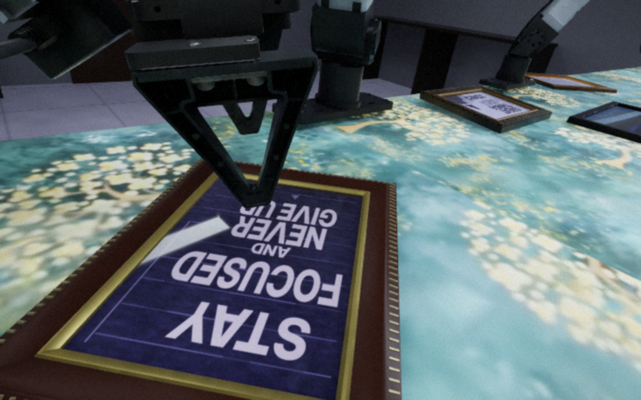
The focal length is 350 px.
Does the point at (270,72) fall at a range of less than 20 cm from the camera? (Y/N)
Y
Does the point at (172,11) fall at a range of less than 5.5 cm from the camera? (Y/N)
N
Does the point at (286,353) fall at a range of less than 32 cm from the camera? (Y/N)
Y
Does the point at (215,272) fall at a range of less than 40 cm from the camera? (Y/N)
Y
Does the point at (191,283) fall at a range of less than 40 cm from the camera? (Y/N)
Y
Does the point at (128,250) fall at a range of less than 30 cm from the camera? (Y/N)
Y
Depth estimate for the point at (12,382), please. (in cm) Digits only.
14
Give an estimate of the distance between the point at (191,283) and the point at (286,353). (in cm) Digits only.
7
